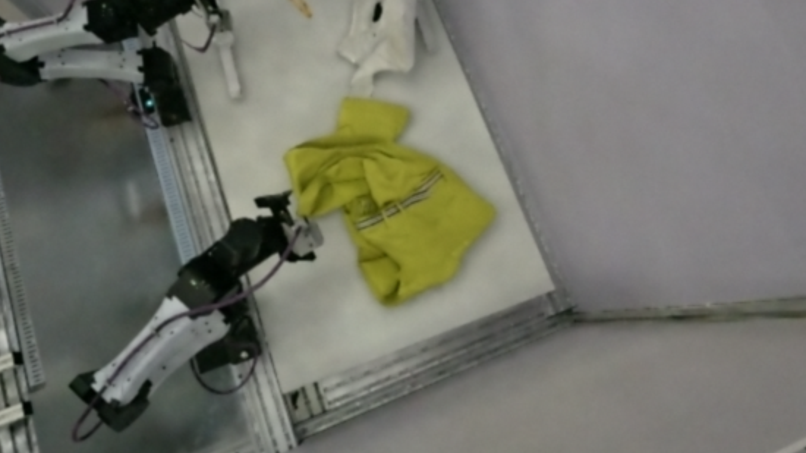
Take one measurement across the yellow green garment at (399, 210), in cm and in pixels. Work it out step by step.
Physical size ~ 47.7 cm
Endpoints: (326, 134), (457, 272)
Size in the image = sqrt((457 - 326)**2 + (272 - 134)**2) = 190 px
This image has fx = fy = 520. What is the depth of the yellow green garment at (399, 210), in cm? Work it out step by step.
Distance = focal length * physical size / size in the image = 520 * 47.7 / 190 = 130.5 cm
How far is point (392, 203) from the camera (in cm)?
126.1
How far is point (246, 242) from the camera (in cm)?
83.6
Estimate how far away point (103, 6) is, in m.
1.003
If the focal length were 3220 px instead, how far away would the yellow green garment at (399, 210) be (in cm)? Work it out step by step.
Distance = focal length * physical size / size in the image = 3220 * 47.7 / 190 = 808.4 cm
